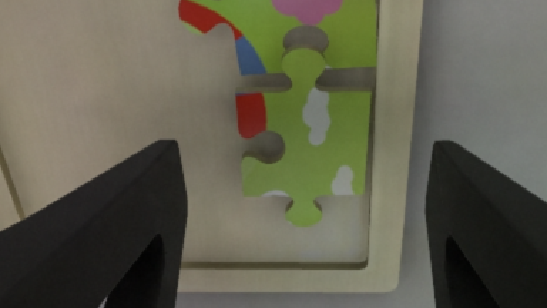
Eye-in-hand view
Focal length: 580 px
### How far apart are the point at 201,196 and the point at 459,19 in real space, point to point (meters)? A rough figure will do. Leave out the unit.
0.07

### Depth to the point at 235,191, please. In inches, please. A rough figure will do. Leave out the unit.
6

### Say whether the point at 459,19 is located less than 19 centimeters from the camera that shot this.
Yes.

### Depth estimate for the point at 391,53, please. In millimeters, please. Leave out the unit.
120

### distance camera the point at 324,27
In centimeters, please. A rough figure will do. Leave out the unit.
12

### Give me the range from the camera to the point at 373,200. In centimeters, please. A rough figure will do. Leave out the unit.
14

